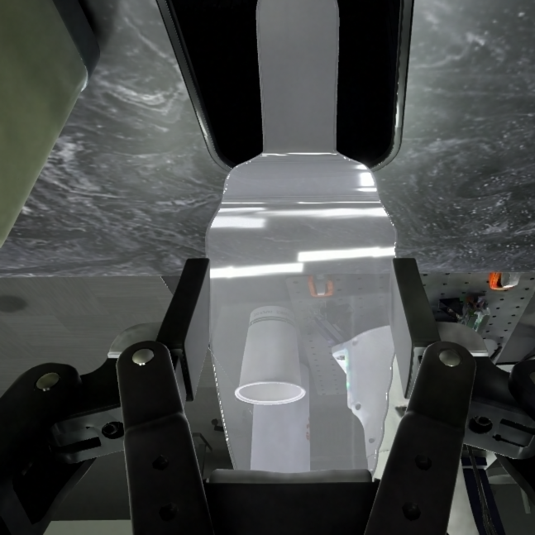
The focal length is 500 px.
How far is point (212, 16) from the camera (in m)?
0.156
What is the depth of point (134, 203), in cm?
35.8
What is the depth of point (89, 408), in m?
0.108
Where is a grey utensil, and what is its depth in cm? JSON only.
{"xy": [286, 244], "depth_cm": 15.2}
